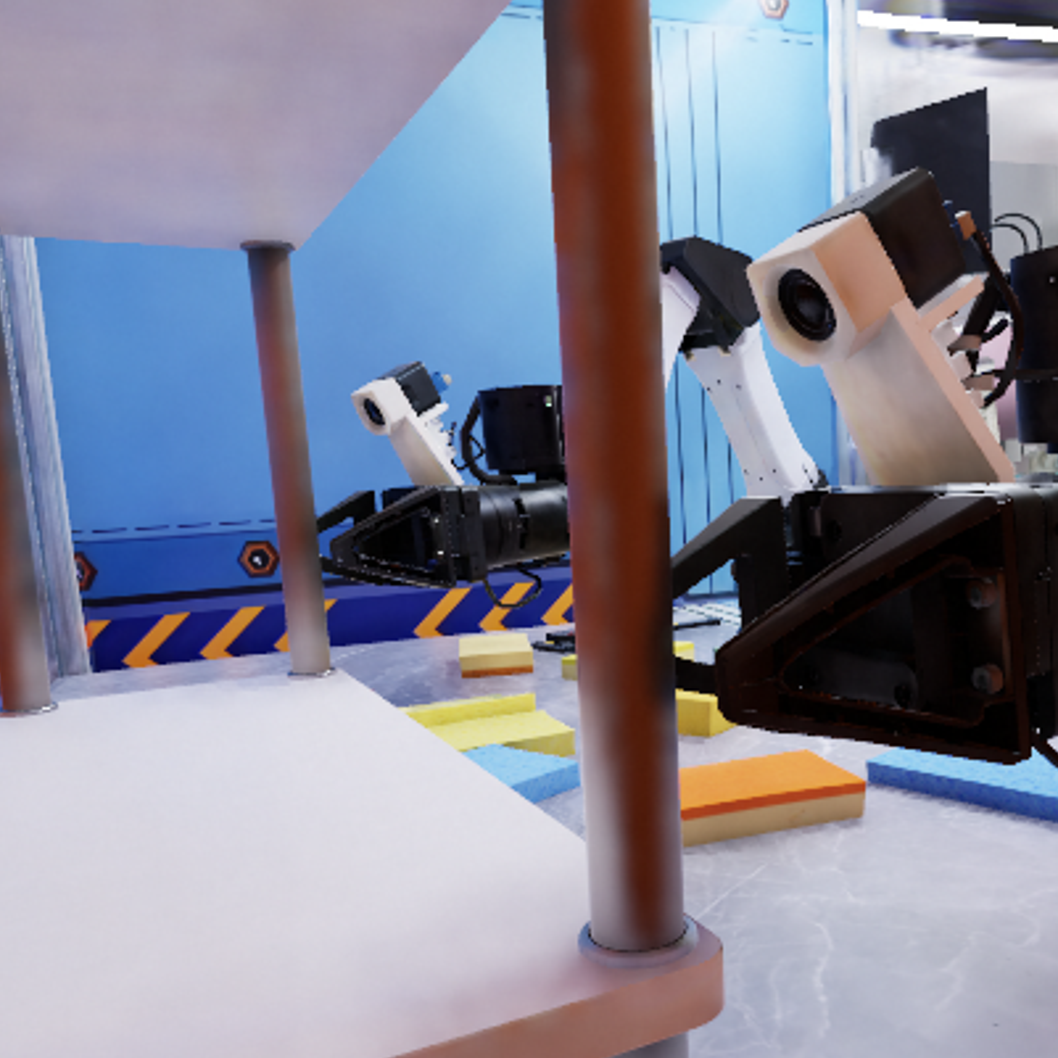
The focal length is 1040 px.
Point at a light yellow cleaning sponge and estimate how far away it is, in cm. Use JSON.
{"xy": [515, 647], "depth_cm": 99.7}
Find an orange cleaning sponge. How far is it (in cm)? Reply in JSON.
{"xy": [811, 798], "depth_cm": 53.0}
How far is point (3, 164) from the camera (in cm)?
46.0
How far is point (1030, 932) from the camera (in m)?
0.405
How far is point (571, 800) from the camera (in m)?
0.593
